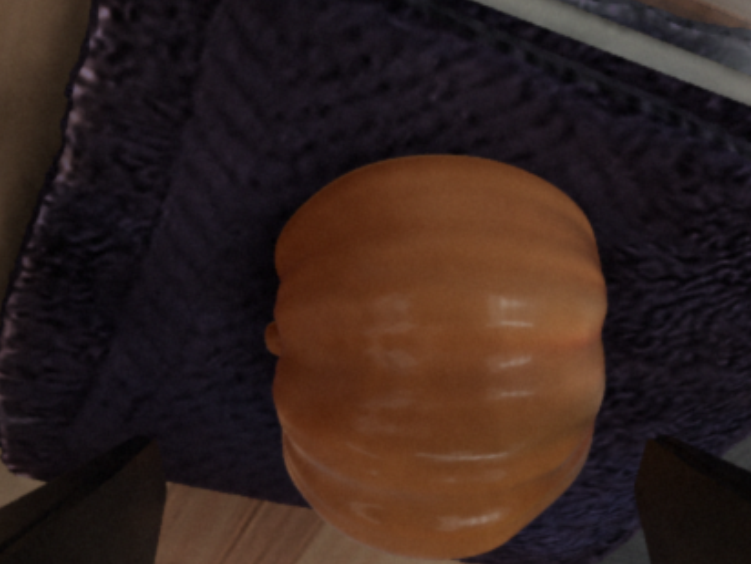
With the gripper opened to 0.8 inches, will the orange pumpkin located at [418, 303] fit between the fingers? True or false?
false

